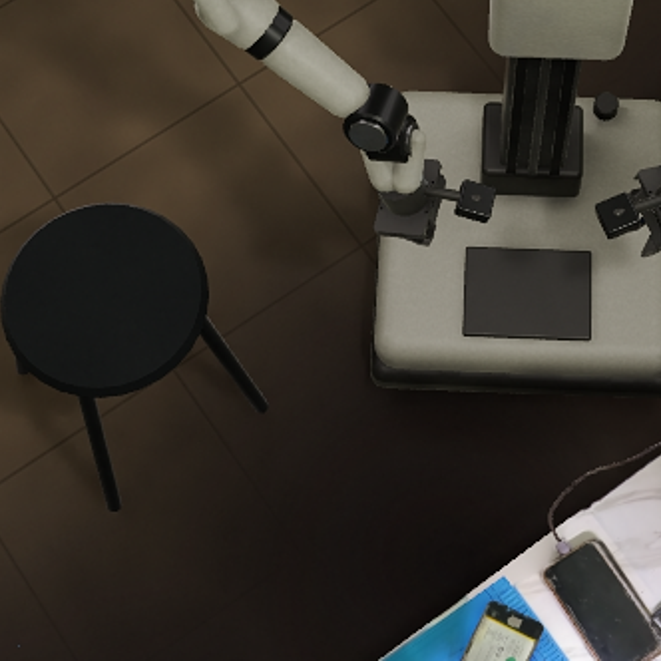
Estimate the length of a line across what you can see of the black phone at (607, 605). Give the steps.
Physical span ≈ 7.8 cm
Opposite edges: (575, 627), (628, 592)
Span in the image = √((628 - 575)² + (627 - 592)²) = 64 px
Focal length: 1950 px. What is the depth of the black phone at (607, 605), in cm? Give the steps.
Depth = focal length × physical span / span in the image = 1950 × 7.8 / 64 = 237.7 cm
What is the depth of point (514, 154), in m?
2.976
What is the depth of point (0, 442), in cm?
316.2
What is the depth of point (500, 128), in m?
3.078
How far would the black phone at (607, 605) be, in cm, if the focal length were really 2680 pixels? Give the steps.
Depth = focal length × physical span / span in the image = 2680 × 7.8 / 64 = 326.6 cm
